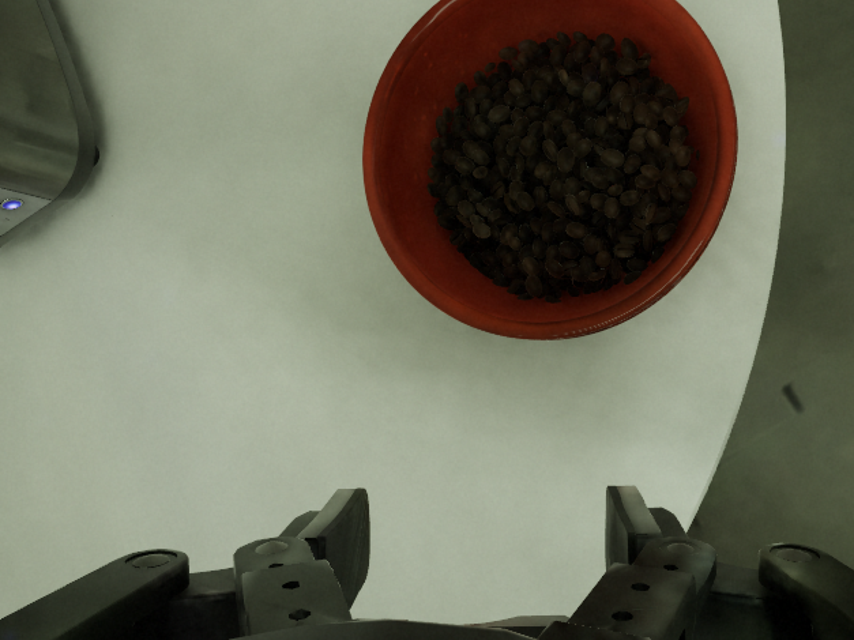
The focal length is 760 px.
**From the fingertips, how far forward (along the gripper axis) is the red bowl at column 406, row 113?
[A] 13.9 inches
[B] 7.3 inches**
[B] 7.3 inches

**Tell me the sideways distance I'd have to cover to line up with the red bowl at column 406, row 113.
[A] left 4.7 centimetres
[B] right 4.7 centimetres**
[A] left 4.7 centimetres

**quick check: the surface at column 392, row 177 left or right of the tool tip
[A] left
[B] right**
[A] left

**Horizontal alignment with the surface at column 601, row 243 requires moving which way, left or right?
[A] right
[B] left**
[A] right

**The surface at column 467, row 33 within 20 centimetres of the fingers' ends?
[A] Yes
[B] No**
[B] No

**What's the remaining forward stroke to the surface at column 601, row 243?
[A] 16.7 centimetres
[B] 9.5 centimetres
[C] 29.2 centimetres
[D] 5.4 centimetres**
[A] 16.7 centimetres

